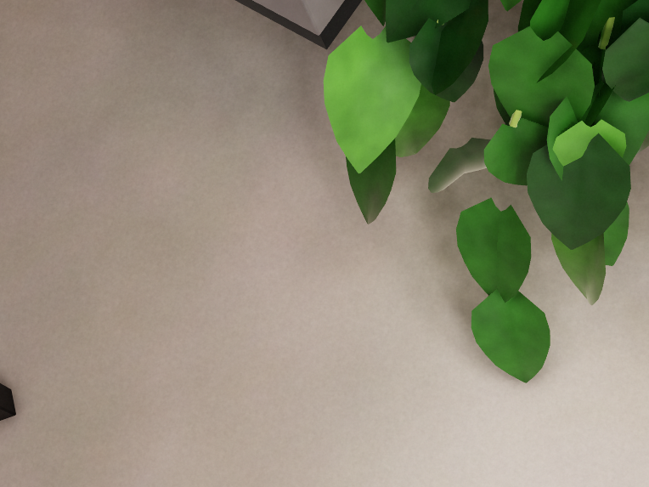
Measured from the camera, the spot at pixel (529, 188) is 83 cm away.
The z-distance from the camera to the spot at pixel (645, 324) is 107 cm.
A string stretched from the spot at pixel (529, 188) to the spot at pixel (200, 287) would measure 42 cm.
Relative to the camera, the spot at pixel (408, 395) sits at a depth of 109 cm.
